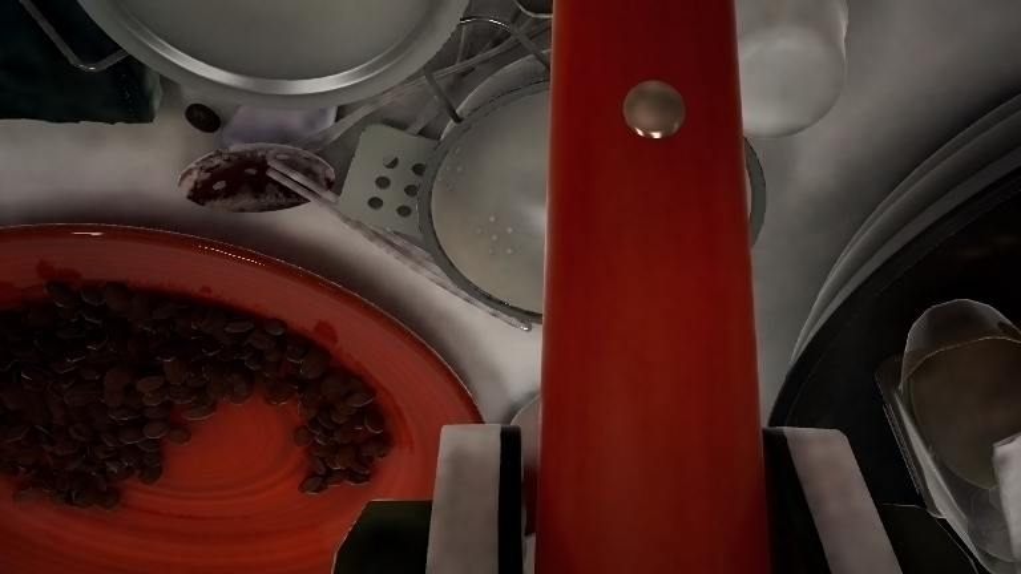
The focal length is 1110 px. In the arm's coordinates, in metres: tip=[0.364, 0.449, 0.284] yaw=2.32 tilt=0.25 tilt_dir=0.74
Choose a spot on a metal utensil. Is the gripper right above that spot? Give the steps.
Metal utensil: pixel (326, 136)
Spot straight below the gripper: above the image
Error right in the image ≈ -0.065 m
Error up in the image ≈ -0.131 m
Image right, in the arm's axes = (cos(yaw), sin(yaw)) = (cos(2.32), sin(2.32)) = (-0.681, 0.732)
Image up, in the arm's axes = (-sin(yaw), cos(yaw)) = (-0.732, -0.681)
Move = error right × image right + error up × image up = -0.065 × (-0.681, 0.732) + (-0.131) × (-0.732, -0.681) = (0.140, 0.042) m
Target = tip + move = (0.364, 0.449) + (0.140, 0.042) = (0.504, 0.491) m
Distance to move = √(0.140² + 0.042²) = 0.146 m
Lined up (within 0.02 m)? 0.146 ≥ 0.02, so no
